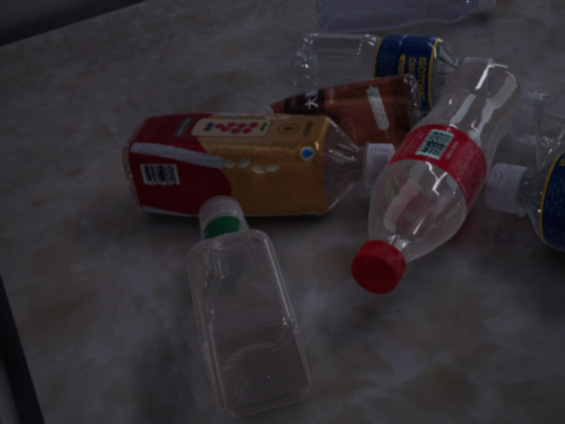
Of the clear plastic bottle @ <237, 275> and the plastic drink bottle @ <252, 148>, which has the smaller depth? Answer: the clear plastic bottle
Work out whether the spot at <384, 316> or the spot at <21, 135> is the more distant one. Answer: the spot at <21, 135>
I'm wondering how far the plastic soda bottle @ <422, 169> is from the clear plastic bottle @ <237, 275>. Roughly is fine. Spell it out. Answer: five inches
